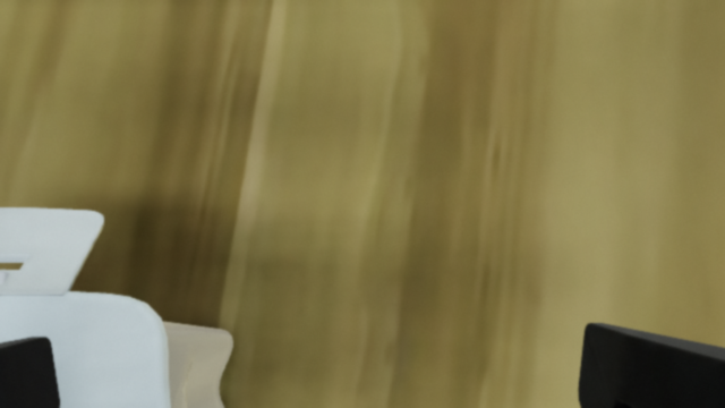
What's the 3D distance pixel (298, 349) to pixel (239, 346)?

About 2.7 cm.

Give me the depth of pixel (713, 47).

About 32.8 cm.

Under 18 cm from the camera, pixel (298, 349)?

No.

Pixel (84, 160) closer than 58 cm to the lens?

Yes.

